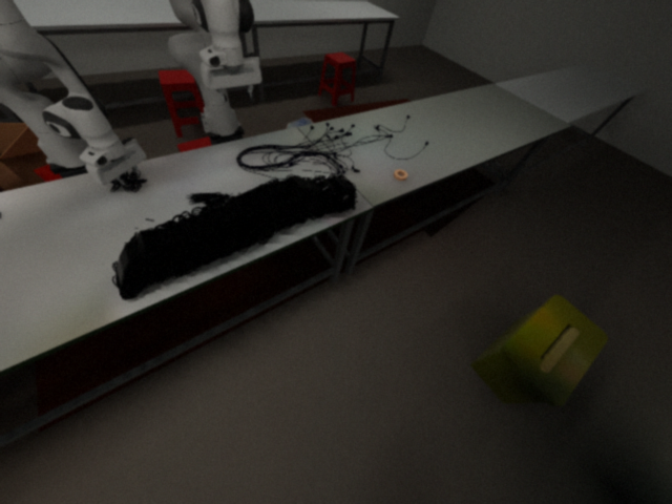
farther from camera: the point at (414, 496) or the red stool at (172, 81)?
The red stool at (172, 81).
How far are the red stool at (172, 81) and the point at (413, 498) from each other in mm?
3271 mm.
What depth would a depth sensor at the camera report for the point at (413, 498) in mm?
1134 mm.
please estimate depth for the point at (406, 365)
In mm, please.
1461 mm.
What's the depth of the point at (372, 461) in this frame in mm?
1190 mm.
